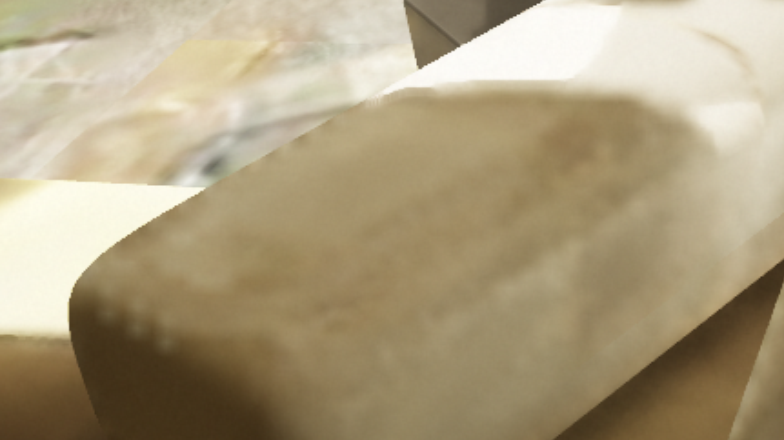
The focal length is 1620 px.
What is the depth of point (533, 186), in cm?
33.5
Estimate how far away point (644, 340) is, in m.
0.358
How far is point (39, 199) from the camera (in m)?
0.497
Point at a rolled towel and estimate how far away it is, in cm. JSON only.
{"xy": [395, 324], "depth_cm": 30.7}
